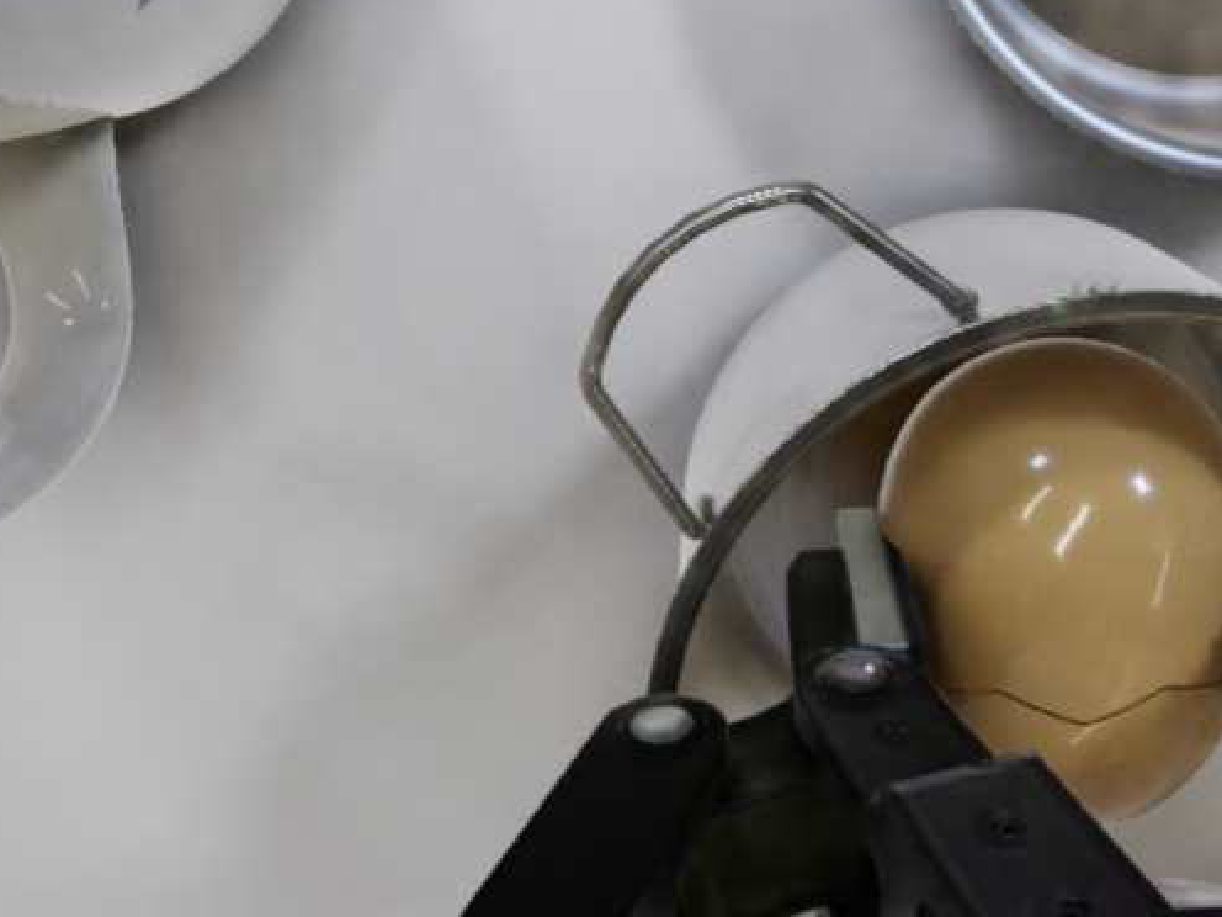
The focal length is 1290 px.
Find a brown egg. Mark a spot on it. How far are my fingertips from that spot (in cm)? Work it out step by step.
Where the fingertips would meet: at (1045, 558), depth ≈ 16.7 cm
Brown egg: at (1045, 494), depth ≈ 13.5 cm
Forward = object depth - fingertip depth = 13.5 - 16.7 = -3.2 cm
Right of the fingertips ≈ -0.7 cm
Down from the fingertips ≈ -1.1 cm
Distance = sqrt(forward^2 + right^2 + down^2) = sqrt((-3.2)^2 + (-0.7)^2 + (-1.1)^2) = 3.5 cm
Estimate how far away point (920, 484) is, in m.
0.144
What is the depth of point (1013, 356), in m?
0.148
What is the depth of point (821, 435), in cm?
12.1
